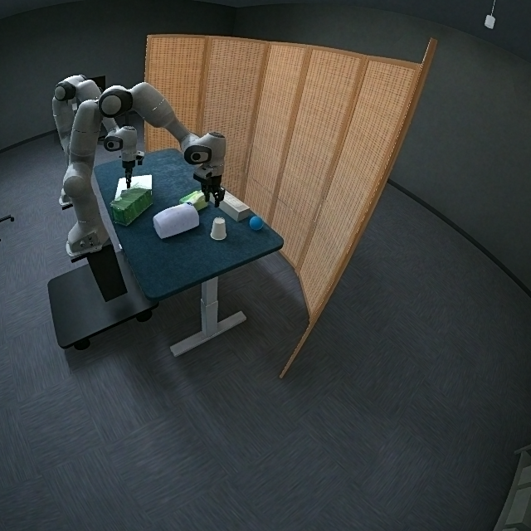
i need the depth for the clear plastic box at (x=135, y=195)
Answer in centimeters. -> The clear plastic box at (x=135, y=195) is at a depth of 117.3 centimeters.
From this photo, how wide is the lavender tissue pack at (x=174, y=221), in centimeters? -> From the image, the width of the lavender tissue pack at (x=174, y=221) is estimated at 12.7 centimeters.
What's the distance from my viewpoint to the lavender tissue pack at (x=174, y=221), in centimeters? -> The lavender tissue pack at (x=174, y=221) appears at a camera distance of 109.9 centimeters.
